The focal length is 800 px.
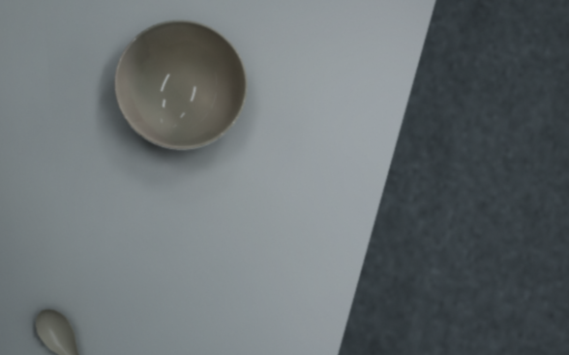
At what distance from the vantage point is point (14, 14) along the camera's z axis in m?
0.97

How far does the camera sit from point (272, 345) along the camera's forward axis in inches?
37.73

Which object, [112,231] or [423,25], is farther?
[423,25]

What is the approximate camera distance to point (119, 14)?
38.80 inches

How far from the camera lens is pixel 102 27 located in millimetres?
981

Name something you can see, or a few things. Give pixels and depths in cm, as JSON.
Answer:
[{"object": "beige bowl", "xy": [164, 91], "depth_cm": 97.4}, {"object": "beige spoon", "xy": [60, 330], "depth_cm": 92.8}]

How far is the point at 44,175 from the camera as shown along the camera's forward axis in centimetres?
95.1

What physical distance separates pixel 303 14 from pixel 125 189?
12.32 inches

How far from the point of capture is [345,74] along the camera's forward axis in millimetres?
1010

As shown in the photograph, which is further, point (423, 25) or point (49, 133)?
point (423, 25)

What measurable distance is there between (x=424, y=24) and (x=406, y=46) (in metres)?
0.04

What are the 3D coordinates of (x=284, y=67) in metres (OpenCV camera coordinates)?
(-0.001, -0.138, 1.002)

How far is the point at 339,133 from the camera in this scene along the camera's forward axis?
1.00 meters

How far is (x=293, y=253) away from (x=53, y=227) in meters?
0.29

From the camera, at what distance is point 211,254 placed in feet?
3.16

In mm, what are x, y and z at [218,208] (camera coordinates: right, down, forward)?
(-80, 38, 971)

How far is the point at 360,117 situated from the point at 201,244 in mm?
253
